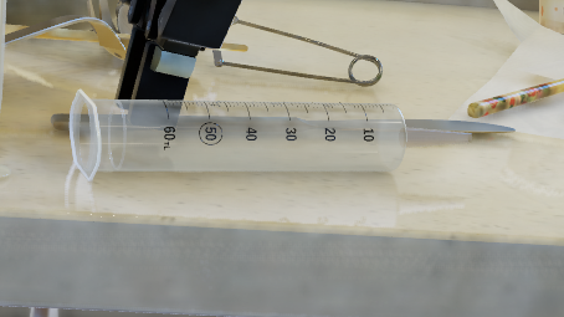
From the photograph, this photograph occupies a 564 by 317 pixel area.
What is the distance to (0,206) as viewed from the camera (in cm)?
60.1

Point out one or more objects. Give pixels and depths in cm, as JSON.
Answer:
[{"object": "metal tea strainer", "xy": [218, 59], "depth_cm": 89.0}, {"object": "clear graduated cylinder", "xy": [312, 123], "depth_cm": 67.5}]

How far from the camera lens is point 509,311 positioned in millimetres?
628

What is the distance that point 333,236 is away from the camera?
0.613 meters

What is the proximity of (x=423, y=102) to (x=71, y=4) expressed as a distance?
22.5cm

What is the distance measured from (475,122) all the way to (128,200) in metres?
0.234

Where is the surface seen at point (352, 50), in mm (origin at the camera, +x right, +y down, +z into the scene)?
(44, -68, 1001)

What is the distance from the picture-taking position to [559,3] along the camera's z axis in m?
1.133

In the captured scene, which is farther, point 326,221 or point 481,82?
point 481,82

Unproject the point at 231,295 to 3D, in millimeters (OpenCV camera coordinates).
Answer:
(-19, 52, 615)

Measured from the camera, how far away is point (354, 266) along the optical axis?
61.7 centimetres

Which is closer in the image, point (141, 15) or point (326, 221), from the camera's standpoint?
point (326, 221)

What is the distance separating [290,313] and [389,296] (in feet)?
0.128

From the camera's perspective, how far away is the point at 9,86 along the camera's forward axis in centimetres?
81.1

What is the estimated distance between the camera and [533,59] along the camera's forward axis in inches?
38.92

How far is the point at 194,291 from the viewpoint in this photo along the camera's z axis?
0.613 metres

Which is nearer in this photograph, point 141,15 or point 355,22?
point 141,15

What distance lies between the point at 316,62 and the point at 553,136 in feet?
0.646
